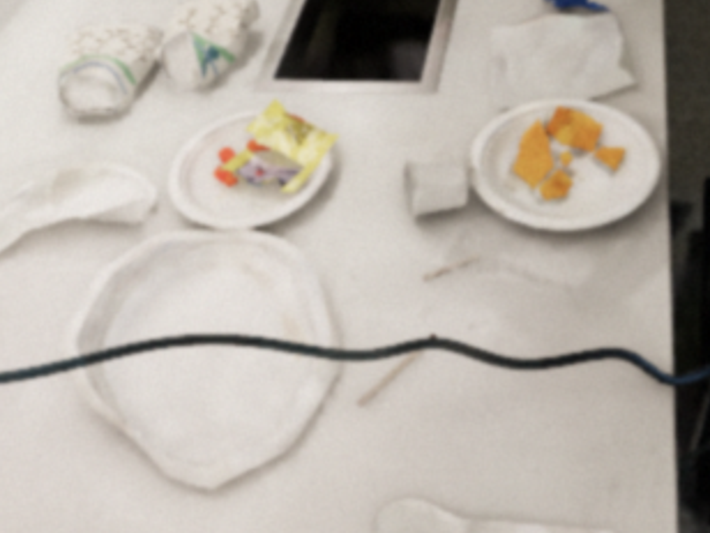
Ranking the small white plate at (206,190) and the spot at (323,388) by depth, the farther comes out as the small white plate at (206,190).
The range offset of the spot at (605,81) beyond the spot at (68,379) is 111 millimeters.
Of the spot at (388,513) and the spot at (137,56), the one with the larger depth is the spot at (137,56).
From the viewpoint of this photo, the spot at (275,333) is 692 millimeters away.
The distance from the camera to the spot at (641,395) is 631 millimeters.
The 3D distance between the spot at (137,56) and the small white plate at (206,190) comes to 198 millimeters.
